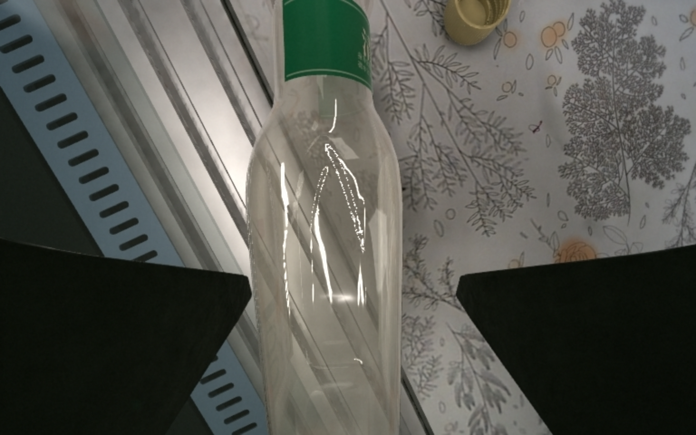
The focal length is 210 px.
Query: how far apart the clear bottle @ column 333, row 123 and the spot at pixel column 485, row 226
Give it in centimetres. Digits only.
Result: 12.1
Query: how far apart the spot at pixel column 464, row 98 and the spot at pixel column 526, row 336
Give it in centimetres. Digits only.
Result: 12.7
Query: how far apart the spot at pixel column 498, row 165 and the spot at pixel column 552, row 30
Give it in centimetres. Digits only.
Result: 8.4
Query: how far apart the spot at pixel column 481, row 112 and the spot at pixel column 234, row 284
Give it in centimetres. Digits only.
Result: 16.1
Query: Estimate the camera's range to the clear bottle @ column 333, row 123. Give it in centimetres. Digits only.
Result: 6.5
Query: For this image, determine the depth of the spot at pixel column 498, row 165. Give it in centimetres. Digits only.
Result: 13.2
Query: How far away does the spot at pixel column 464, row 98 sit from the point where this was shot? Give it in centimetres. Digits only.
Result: 12.6
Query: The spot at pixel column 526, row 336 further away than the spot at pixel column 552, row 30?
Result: no
